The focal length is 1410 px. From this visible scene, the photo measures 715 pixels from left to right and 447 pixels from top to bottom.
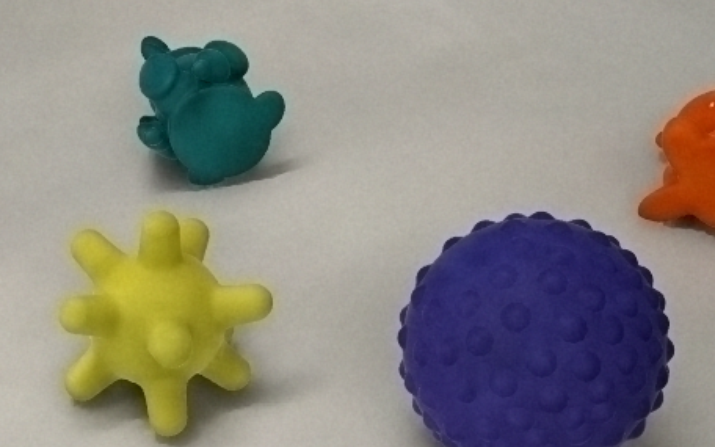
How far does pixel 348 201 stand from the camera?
593 millimetres

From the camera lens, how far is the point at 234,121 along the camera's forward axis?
0.579 metres

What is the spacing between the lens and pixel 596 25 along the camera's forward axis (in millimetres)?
737

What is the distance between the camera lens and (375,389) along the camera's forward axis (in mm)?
501

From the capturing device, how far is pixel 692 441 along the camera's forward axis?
19.50 inches

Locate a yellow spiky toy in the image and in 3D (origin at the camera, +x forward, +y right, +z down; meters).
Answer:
(173, 325), at (0.445, -0.059, 0.032)

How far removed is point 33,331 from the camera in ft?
1.669

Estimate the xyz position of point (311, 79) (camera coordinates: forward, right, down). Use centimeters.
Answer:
(67.2, -2.2, -6.8)

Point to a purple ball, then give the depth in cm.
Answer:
[515, 341], 42.1 cm

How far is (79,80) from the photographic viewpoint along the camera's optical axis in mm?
654

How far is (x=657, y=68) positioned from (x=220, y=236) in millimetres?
256

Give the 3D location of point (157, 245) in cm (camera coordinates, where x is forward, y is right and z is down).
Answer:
(45.5, -6.5, 0.7)

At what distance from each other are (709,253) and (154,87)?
0.764 feet

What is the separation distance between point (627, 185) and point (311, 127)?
0.139 m

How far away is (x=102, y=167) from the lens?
1.963ft
